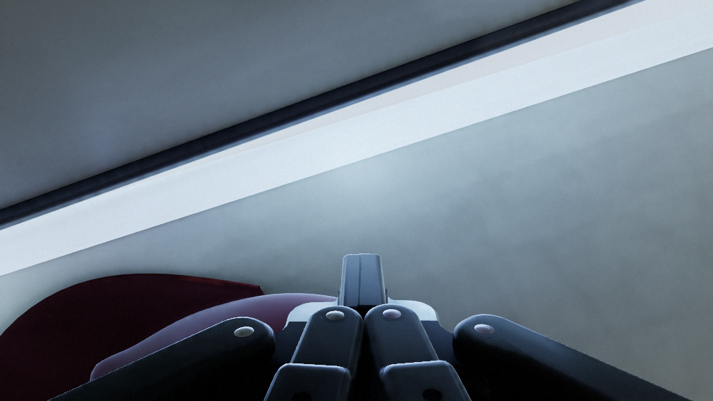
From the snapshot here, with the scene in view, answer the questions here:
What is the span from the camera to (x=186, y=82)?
0.112 metres

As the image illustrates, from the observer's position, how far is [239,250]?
0.668 feet

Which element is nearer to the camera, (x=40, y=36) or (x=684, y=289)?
(x=40, y=36)

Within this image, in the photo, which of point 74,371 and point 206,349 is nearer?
point 206,349

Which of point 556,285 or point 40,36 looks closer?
point 40,36

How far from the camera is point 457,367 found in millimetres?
84

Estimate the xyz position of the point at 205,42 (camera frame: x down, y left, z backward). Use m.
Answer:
(-0.036, 0.034, -0.096)

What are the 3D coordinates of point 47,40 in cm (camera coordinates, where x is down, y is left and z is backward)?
(-2.9, 5.6, -7.8)

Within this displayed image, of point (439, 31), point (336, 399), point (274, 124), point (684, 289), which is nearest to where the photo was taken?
point (336, 399)

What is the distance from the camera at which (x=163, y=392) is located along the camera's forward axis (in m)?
0.070

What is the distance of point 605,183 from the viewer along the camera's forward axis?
0.624 ft

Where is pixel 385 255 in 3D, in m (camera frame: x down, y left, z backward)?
(0.025, -0.013, -0.198)

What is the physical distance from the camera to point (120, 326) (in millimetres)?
200

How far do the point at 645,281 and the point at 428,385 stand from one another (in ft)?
0.559

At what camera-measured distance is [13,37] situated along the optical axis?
0.074m

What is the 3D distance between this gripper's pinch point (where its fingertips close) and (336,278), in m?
0.063

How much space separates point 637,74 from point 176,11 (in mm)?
194

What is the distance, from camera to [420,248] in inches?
7.73

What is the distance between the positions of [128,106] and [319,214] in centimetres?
10.1

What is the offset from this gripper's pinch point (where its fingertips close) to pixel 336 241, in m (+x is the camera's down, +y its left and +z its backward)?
(-0.007, 0.011, -0.062)

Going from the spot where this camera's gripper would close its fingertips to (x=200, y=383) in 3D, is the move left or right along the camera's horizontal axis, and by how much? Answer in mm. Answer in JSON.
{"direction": "left", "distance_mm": 29}

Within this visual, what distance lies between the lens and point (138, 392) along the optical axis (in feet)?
0.226

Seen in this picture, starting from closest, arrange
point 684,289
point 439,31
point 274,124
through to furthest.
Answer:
point 439,31, point 274,124, point 684,289

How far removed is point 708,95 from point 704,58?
0.66 inches

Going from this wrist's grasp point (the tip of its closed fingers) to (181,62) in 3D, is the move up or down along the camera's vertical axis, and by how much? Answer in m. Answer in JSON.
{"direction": "up", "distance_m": 0.059}

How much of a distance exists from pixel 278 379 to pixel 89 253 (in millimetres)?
187

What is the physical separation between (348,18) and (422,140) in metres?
0.098
